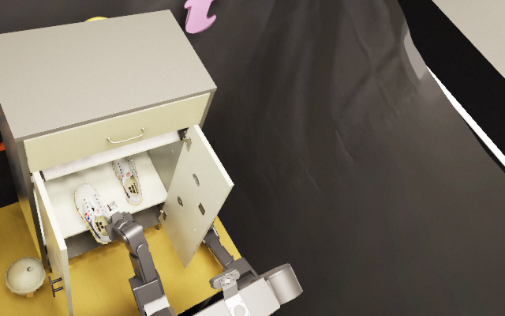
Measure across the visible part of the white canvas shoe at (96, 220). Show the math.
Actual span ~ 24.6 cm
Endpoints: (79, 185), (107, 243)
Span in pixels = sqrt((107 - 79)**2 + (243 - 185)**2) = 64 px
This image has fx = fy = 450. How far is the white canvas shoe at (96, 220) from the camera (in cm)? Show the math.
Depth = focal length * actual span / span in pixels = 450 * 24.6 / 64 = 173.0 cm
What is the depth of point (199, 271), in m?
2.105
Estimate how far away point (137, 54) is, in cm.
127.5
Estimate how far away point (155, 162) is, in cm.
192.6
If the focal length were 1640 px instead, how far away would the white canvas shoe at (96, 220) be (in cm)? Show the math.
Depth = focal length * actual span / span in pixels = 1640 * 24.6 / 64 = 630.4 cm
